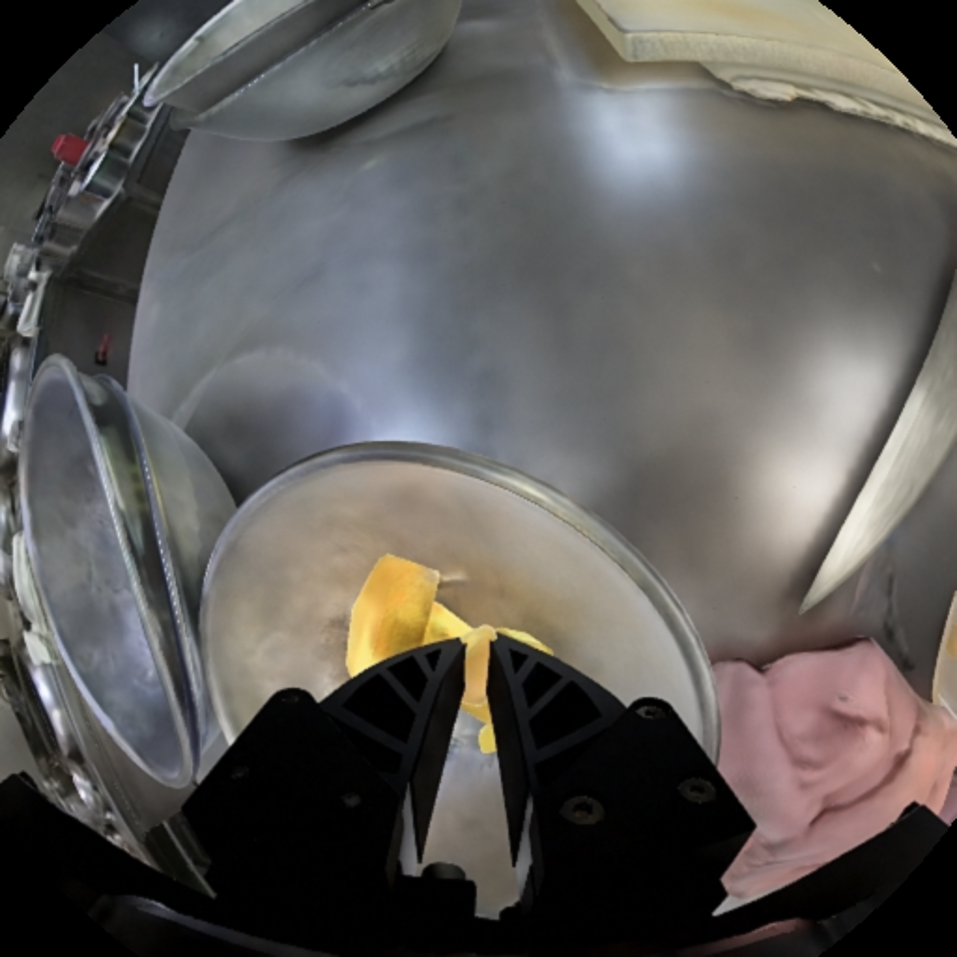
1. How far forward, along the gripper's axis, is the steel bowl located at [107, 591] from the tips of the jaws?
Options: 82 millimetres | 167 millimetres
82 millimetres
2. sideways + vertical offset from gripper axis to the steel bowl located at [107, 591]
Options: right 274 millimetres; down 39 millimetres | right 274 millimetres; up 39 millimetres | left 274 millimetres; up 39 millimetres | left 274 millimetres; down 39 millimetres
left 274 millimetres; down 39 millimetres
